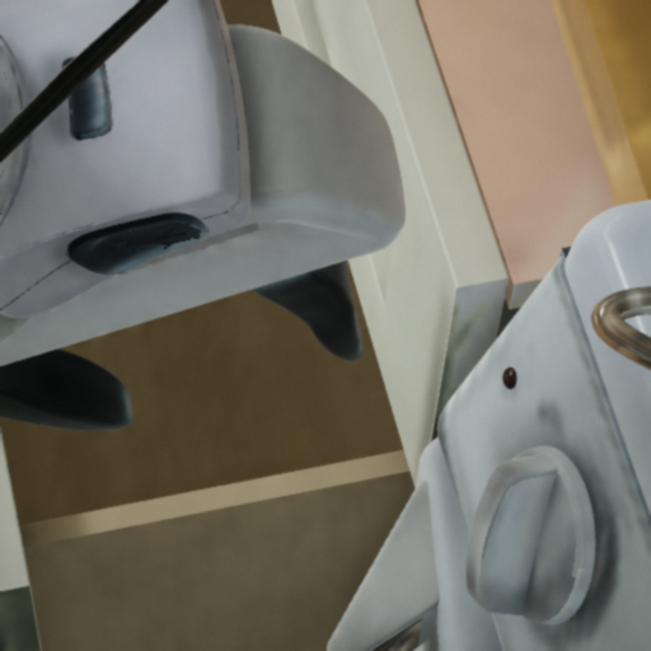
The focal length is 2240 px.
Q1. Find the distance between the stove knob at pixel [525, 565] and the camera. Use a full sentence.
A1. In this image, the depth of the stove knob at pixel [525, 565] is roughly 69.4 cm.

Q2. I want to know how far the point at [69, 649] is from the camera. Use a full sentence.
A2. Measured from the camera, the point at [69, 649] is 97.7 cm away.

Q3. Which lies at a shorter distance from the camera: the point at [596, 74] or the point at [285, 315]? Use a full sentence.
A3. Of the point at [596, 74] and the point at [285, 315], the one in front from the camera's view is the point at [596, 74].

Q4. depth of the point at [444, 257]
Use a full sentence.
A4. The distance from the camera to the point at [444, 257] comes out to 73.9 cm.

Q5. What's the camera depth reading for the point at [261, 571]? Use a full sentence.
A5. Relative to the camera, the point at [261, 571] sits at a depth of 95.7 cm.

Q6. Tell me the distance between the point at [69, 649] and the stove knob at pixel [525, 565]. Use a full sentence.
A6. Going straight from the point at [69, 649] to the stove knob at pixel [525, 565] covers 33.9 cm.

